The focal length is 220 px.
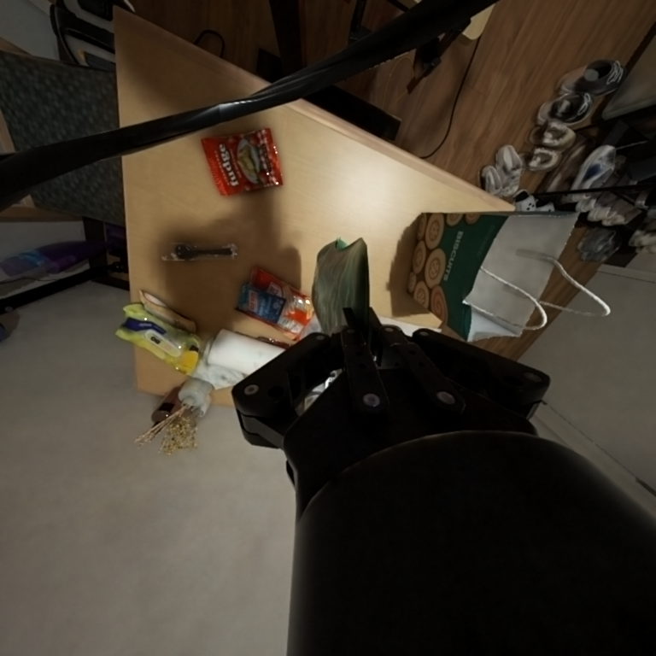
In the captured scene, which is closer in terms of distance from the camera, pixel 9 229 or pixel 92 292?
pixel 9 229

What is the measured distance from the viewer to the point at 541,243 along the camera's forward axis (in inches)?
14.34

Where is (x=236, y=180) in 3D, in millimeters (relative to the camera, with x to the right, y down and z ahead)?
(-200, -321, 471)

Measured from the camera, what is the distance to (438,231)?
0.472 metres

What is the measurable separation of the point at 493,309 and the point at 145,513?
91.5 centimetres

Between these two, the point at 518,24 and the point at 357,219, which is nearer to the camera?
the point at 357,219

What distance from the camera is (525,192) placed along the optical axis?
1210 millimetres

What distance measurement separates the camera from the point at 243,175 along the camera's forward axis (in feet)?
1.529

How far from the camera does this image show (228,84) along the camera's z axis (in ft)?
1.360

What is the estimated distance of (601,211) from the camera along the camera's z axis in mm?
1062

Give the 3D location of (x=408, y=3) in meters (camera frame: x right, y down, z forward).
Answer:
(0.141, -0.568, 0.378)

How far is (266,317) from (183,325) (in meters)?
0.236

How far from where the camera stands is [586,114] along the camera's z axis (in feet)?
3.388

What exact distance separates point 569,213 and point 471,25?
1.293 ft

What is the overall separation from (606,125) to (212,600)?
233.2 centimetres

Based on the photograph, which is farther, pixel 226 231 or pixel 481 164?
pixel 481 164

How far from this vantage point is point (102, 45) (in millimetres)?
706
